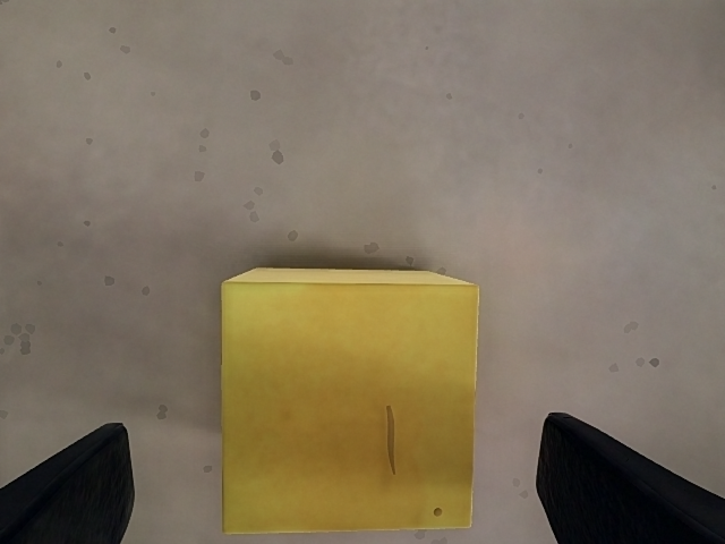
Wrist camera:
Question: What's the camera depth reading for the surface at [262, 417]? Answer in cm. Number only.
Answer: 12.0

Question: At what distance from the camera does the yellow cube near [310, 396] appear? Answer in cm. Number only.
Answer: 12.1

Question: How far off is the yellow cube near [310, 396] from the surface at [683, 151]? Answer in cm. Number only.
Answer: 16.1

